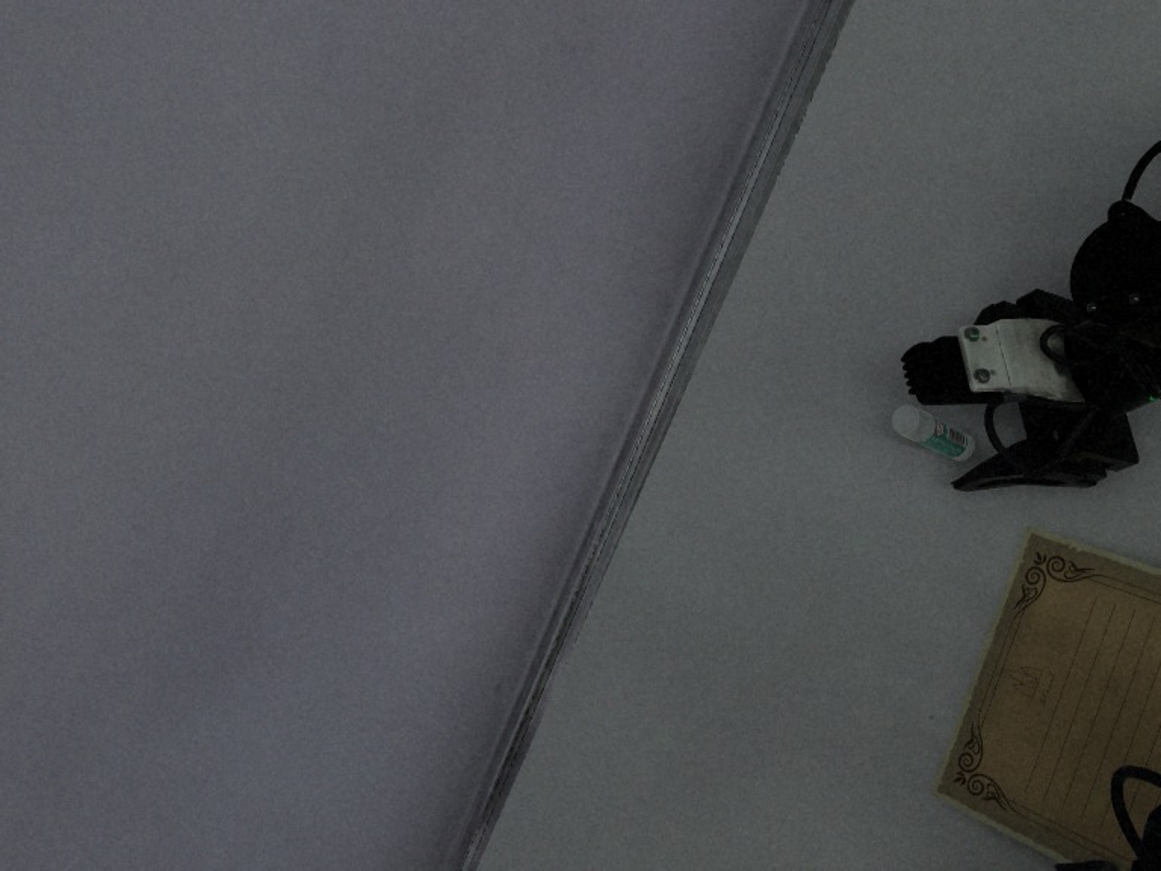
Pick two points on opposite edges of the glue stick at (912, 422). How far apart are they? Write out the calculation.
Physical size ~ 2.7 cm
Opposite edges: (893, 413), (932, 432)
Size in pixels = sqrt((932 - 893)**2 + (432 - 413)**2) = 43 px
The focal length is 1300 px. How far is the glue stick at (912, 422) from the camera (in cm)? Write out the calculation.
Depth = focal length * physical size / size in pixels = 1300 * 2.7 / 43 = 81.6 cm
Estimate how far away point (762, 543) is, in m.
0.948
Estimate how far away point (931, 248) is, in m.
0.911
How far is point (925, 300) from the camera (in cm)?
90.5
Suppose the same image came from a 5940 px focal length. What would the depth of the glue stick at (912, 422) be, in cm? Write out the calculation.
Depth = focal length * physical size / size in pixels = 5940 * 2.7 / 43 = 373.0 cm
